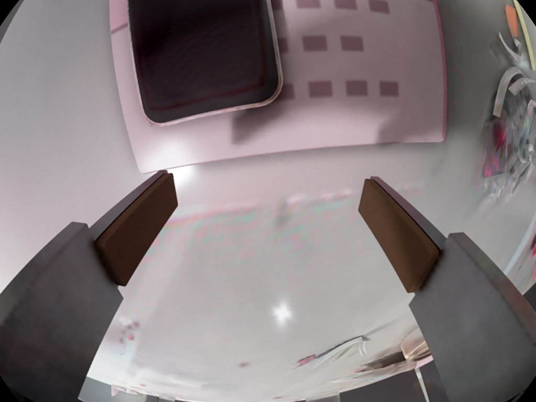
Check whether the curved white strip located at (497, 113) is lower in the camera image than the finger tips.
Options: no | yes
no

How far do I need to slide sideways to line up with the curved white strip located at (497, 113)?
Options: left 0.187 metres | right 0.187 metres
right 0.187 metres

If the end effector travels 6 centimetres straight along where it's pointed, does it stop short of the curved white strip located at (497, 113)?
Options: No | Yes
No

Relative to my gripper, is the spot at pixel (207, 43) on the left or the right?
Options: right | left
left

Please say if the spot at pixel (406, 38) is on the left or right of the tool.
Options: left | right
right

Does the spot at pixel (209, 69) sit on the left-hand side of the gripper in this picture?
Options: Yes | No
Yes

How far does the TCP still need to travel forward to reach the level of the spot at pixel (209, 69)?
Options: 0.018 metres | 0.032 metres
0.032 metres

